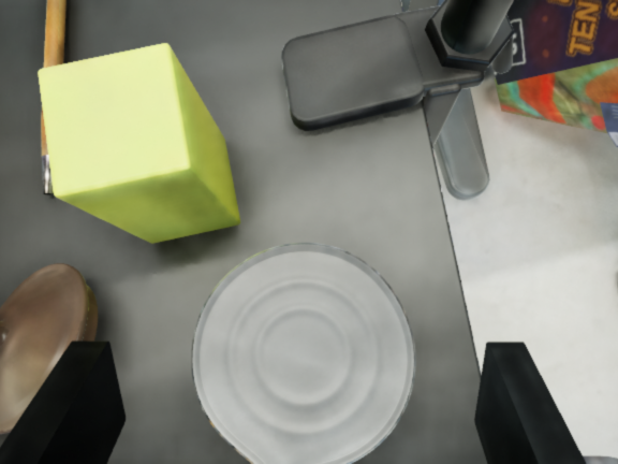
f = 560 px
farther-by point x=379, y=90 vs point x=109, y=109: 5.3 cm
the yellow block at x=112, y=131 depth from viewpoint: 11.9 cm
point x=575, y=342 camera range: 85.0 cm
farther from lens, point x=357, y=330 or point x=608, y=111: Point x=608, y=111
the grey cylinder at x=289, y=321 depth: 10.9 cm
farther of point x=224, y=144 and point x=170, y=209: Point x=224, y=144
